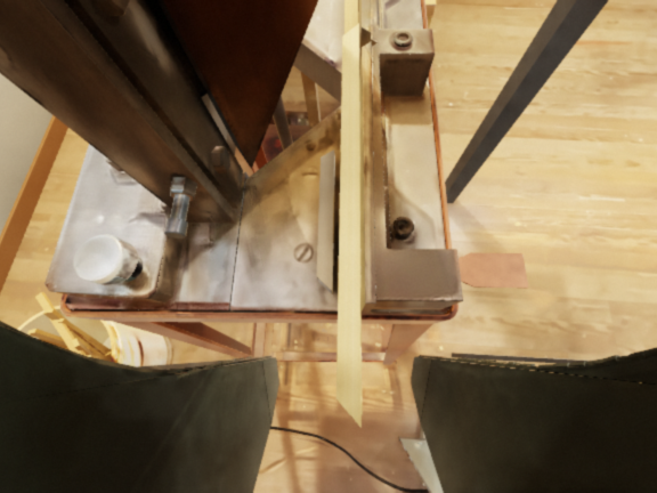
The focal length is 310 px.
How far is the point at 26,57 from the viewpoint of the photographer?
0.089 m

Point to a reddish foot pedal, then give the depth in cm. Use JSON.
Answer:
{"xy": [472, 275], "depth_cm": 71.3}

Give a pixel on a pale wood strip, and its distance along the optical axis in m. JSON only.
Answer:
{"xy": [349, 115], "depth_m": 0.171}

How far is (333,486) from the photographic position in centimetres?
94.7

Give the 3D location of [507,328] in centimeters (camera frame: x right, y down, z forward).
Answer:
(63.8, 29.1, 106.2)

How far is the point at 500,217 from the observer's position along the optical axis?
1.192m

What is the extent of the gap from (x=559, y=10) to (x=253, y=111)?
0.679m

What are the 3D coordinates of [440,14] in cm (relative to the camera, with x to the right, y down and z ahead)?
(58.3, -119.5, 155.2)

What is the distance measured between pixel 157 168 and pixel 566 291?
136.0 cm

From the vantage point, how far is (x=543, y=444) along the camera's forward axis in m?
0.039

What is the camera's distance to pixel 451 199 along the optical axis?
1.177m

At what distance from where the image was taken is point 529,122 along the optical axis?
1.323 m

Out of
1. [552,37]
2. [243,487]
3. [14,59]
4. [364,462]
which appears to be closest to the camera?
[243,487]

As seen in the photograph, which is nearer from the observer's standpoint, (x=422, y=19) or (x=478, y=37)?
(x=422, y=19)

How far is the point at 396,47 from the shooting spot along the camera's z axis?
0.644ft

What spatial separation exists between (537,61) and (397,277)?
71.1 centimetres

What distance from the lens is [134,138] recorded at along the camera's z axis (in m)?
0.122

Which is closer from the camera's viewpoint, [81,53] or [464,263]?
[81,53]

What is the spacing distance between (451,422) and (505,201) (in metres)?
1.358
